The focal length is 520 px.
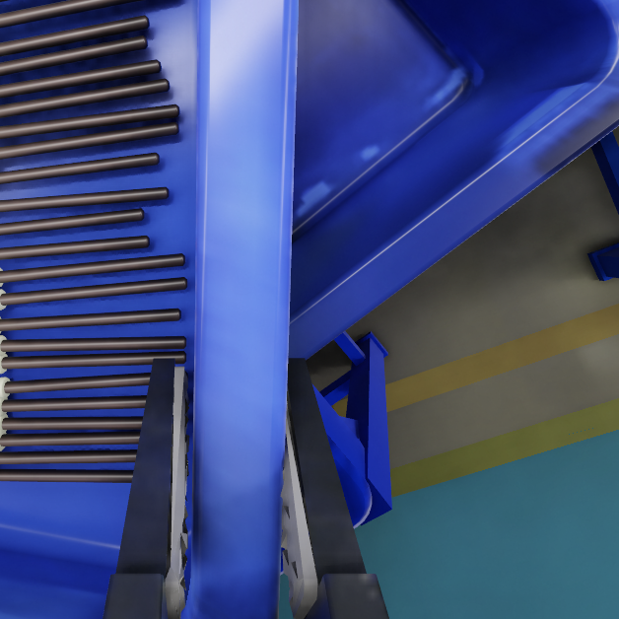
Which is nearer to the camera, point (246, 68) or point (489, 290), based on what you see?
point (246, 68)

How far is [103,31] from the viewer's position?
10.2cm

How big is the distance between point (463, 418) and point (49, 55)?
110.4cm

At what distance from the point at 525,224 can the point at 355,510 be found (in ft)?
2.137

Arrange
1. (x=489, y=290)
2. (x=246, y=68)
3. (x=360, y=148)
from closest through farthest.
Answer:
(x=246, y=68)
(x=360, y=148)
(x=489, y=290)

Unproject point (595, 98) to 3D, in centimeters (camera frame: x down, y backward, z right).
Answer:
(-5.7, -14.6, 7.2)

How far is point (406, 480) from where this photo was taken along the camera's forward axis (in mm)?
1158

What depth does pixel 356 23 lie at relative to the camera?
0.701ft

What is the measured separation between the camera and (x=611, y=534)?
1.200 metres

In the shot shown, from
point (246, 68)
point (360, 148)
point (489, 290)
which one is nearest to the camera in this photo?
point (246, 68)

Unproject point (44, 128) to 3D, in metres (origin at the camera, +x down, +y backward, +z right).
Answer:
(-0.043, -0.107, -0.062)

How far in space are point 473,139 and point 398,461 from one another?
1034 millimetres

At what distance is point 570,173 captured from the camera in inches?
39.41

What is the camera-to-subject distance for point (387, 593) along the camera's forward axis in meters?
1.231

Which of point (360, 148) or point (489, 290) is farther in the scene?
point (489, 290)

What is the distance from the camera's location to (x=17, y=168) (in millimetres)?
115

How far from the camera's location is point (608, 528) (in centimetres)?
119.6

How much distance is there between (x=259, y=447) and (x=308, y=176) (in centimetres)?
16.2

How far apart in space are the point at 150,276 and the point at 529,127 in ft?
0.358

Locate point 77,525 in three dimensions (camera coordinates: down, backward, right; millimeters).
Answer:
(56, -139, -63)

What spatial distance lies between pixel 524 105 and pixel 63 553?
0.183m

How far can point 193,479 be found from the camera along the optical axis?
0.098 metres
